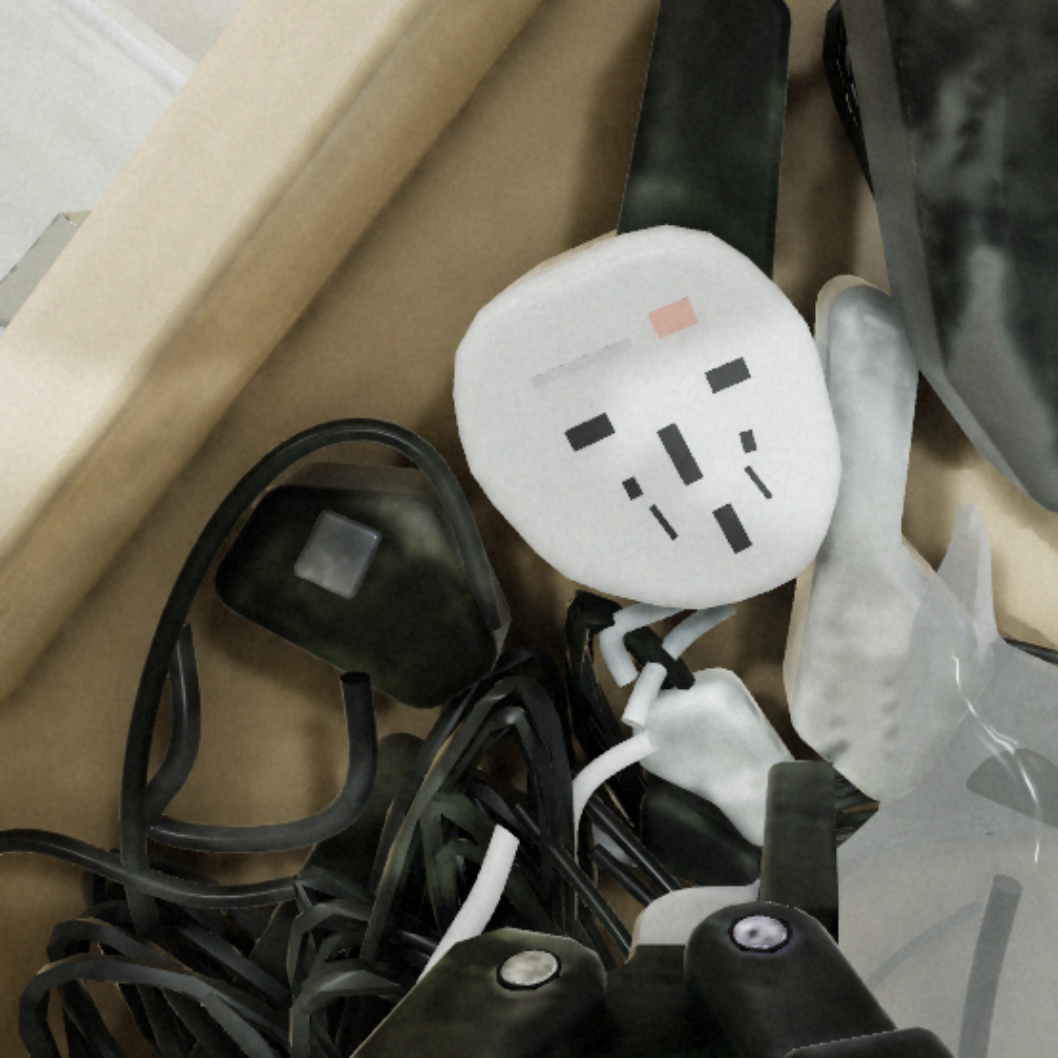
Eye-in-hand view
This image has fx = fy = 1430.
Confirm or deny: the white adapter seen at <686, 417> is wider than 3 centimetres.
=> yes
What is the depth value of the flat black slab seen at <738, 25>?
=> 20.6 centimetres
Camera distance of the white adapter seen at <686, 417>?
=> 21.0 centimetres
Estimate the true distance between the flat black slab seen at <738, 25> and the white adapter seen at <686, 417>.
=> 5.7 centimetres
